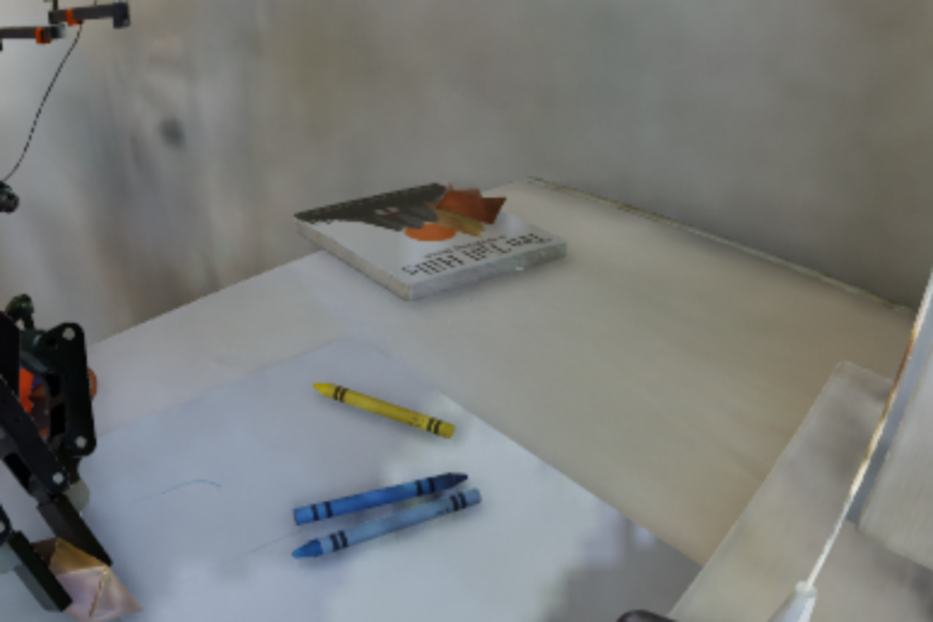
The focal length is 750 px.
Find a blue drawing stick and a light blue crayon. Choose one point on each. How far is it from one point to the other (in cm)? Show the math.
Blue drawing stick: at (312, 514), depth: about 34.1 cm
Light blue crayon: at (309, 550), depth: about 32.3 cm
Gap across the image: about 1.4 cm
Depth gap = 34.1 - 32.3 = 1.8 cm
Total distance = sqrt(gap across the image^2 + depth gap^2) = sqrt(1.4^2 + 1.8^2) = 2.3 cm
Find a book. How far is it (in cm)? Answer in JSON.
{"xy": [408, 249], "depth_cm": 57.5}
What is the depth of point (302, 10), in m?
0.888
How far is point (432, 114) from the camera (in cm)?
82.6
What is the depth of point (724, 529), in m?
0.342
